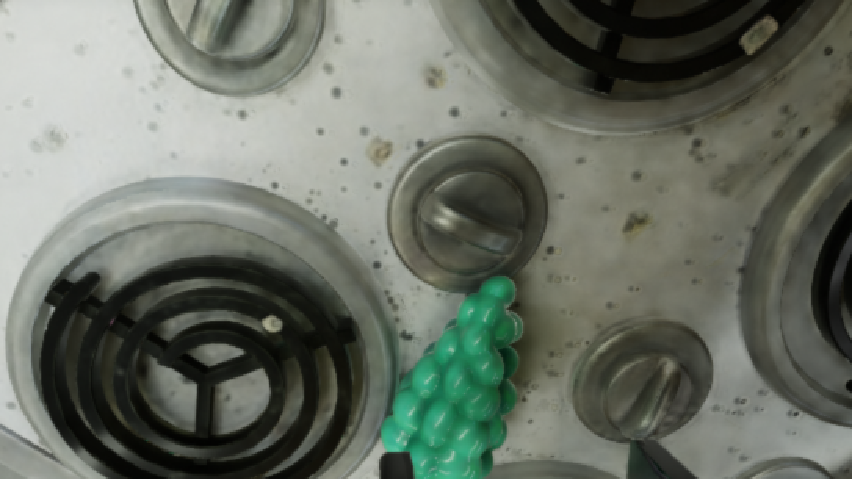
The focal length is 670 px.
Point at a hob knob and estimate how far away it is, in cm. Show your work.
Position in the image: (649, 396)
Edge pixels: (603, 414), (689, 371)
Size in the image = √((689 - 603)² + (414 - 371)²) = 96 px
Real size ≈ 3.4 cm
Distance = focal length × real size / size in the image = 670 × 3.4 / 96 = 23.7 cm
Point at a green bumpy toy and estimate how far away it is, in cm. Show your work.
Position in the image: (472, 359)
Edge pixels: (413, 367), (510, 413)
Size in the image = √((510 - 413)² + (413 - 367)²) = 107 px
Real size ≈ 3.7 cm
Distance = focal length × real size / size in the image = 670 × 3.7 / 107 = 23.2 cm
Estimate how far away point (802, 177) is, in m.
0.221
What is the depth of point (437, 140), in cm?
21.2
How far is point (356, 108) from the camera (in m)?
0.208
